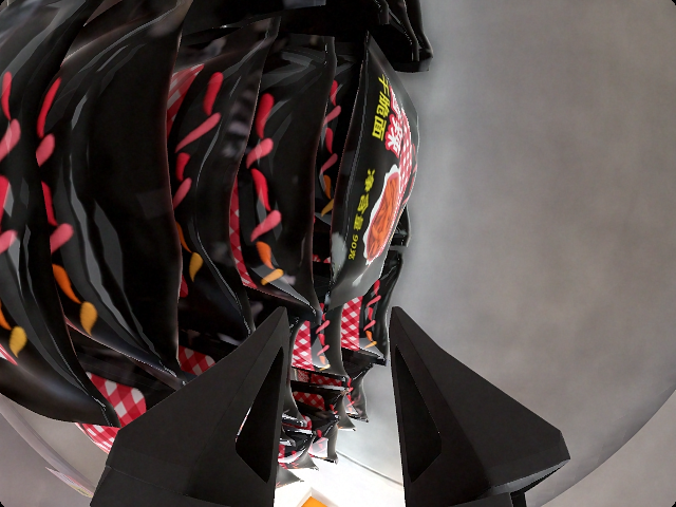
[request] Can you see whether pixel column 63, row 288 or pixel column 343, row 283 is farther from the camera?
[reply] Pixel column 343, row 283
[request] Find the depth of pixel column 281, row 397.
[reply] 0.092 metres
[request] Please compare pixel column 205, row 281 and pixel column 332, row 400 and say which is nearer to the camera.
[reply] Pixel column 205, row 281
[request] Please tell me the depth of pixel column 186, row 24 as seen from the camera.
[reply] 0.108 metres
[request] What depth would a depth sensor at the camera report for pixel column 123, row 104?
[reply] 0.052 metres
